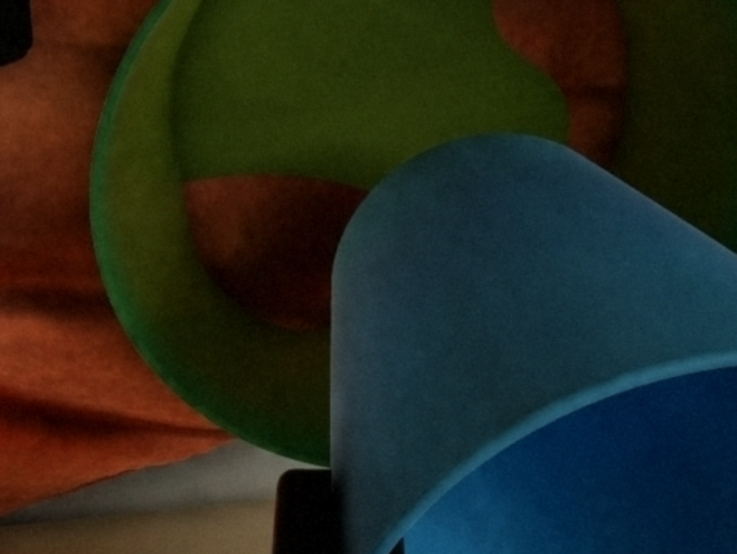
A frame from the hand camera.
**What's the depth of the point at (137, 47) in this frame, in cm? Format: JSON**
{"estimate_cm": 13.6}

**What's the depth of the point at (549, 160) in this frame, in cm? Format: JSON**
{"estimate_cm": 13.9}

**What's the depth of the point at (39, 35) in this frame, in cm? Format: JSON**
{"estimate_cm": 18.5}

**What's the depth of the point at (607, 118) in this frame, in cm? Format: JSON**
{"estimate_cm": 20.3}

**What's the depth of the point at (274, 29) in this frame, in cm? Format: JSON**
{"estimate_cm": 18.1}

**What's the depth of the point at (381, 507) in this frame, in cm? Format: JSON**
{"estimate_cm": 8.9}

